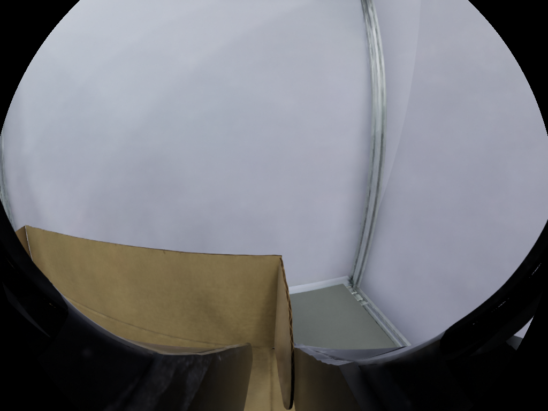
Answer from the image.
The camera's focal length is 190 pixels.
Verify: TCP axis passes within 3 centimetres of pixel (x=267, y=194). Write 1 for yes and 0 for no. 0
What's the left-right separation from the fingertips to pixel (x=117, y=185) in cm? 34.1 centimetres left
What is the vertical displacement of pixel (x=117, y=185) from the gripper axis in the gripper's own frame in cm? 7.9 centimetres up
In the left-right direction, how far is pixel (x=131, y=232) from the fingers in cm? 32.7 centimetres left
